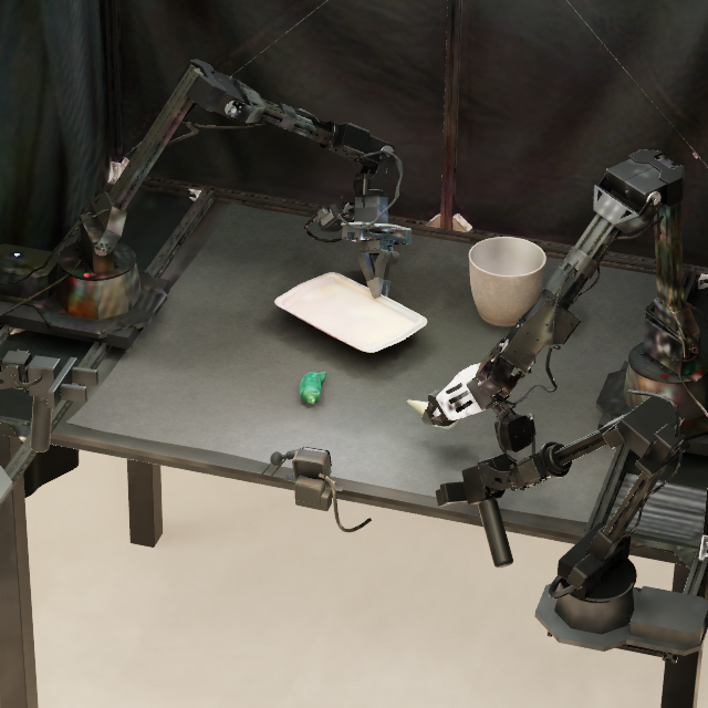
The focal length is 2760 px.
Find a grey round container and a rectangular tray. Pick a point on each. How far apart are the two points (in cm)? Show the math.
Grey round container: pixel (496, 284), depth ≈ 441.4 cm
Rectangular tray: pixel (340, 298), depth ≈ 447.7 cm
Gap in the image plane ≈ 25.0 cm
Depth gap = 447.7 - 441.4 = 6.3 cm
Total distance = √(gap in the image plane² + depth gap²) = √(25.0² + 6.3²) = 25.8 cm
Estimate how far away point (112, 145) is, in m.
4.828
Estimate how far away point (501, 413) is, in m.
4.055
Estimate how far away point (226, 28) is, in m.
4.665
